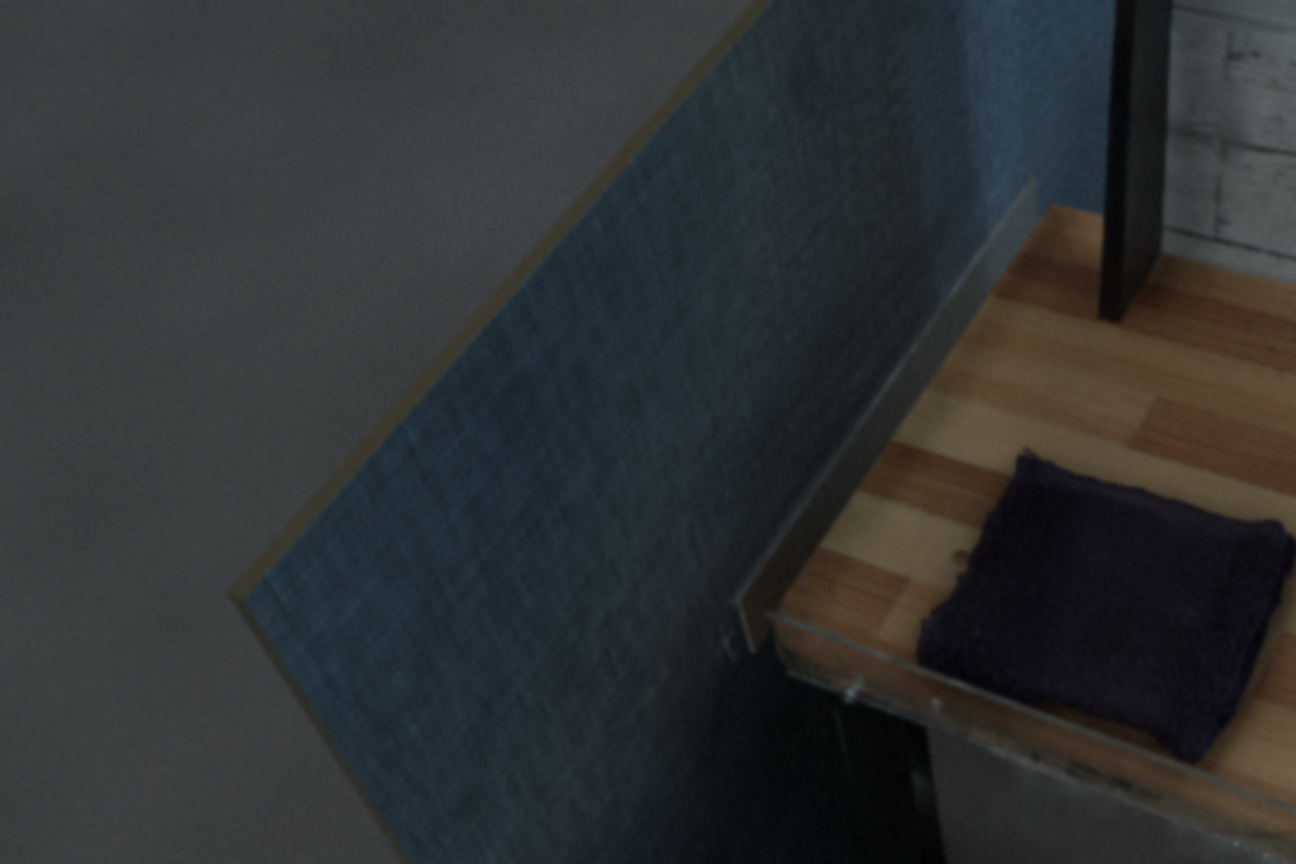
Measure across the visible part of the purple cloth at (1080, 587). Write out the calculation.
True size ≈ 10.7 cm
Edge pixels: (973, 550), (1259, 651)
Size in the image = √((1259 - 973)² + (651 - 550)²) = 303 px
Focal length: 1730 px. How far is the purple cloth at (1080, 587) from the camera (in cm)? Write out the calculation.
Distance from the camera = focal length · true size / size in the image = 1730 · 10.7 / 303 = 61.1 cm
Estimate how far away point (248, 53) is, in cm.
190.6
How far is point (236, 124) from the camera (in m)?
1.82
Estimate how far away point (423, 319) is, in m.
1.58
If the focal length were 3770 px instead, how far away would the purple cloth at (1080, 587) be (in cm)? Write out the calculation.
Distance from the camera = focal length · true size / size in the image = 3770 · 10.7 / 303 = 133.1 cm
